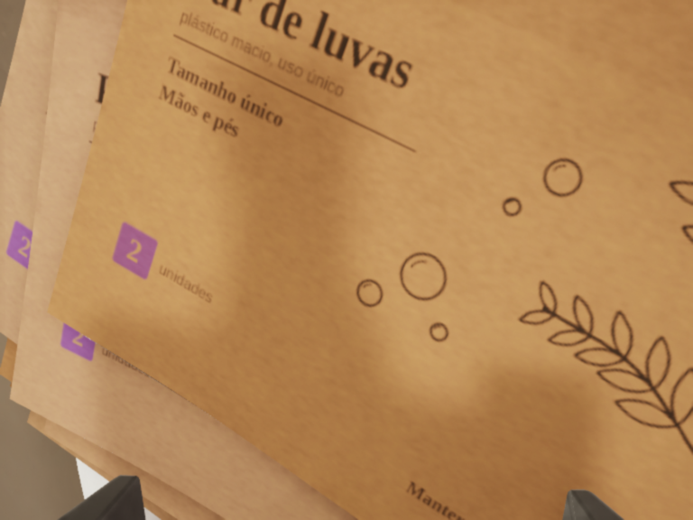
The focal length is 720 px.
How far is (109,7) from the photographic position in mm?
167

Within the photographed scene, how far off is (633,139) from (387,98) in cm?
4.7

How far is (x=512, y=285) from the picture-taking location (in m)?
0.141

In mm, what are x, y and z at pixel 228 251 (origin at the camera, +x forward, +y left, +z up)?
(166, 27, 2)

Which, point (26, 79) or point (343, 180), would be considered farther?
point (26, 79)

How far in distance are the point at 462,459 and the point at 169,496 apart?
0.089 m

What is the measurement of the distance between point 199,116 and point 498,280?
7.6 cm

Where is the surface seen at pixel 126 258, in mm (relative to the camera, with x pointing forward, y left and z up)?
(178, 55, 0)

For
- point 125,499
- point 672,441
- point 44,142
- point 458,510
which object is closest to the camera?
point 125,499

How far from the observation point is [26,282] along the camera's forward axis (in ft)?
0.643

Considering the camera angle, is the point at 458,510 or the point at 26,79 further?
the point at 26,79

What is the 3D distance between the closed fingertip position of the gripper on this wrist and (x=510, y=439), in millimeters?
52

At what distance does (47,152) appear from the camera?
0.184 metres

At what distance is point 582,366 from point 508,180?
0.127 ft

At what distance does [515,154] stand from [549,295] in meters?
0.028

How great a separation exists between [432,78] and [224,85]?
0.156ft

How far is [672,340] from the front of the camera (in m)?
0.131

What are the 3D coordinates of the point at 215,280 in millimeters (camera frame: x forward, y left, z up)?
(169, 31, -5)

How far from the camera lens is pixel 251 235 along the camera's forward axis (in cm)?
16.3

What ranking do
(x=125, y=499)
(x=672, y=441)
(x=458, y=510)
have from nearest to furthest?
(x=125, y=499) < (x=672, y=441) < (x=458, y=510)

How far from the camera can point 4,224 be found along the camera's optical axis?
0.199 metres

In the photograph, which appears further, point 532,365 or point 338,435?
point 338,435

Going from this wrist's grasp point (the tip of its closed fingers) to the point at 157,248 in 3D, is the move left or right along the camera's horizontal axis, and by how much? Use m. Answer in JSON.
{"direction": "left", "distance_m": 0.047}

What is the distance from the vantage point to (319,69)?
0.486 ft

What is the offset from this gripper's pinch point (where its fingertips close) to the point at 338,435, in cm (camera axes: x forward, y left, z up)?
(5.7, 0.2, -0.2)

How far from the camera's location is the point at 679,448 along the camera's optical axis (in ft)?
0.438

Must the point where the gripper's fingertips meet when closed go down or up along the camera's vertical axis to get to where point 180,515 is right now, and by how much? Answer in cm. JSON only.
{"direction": "down", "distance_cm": 3.3}
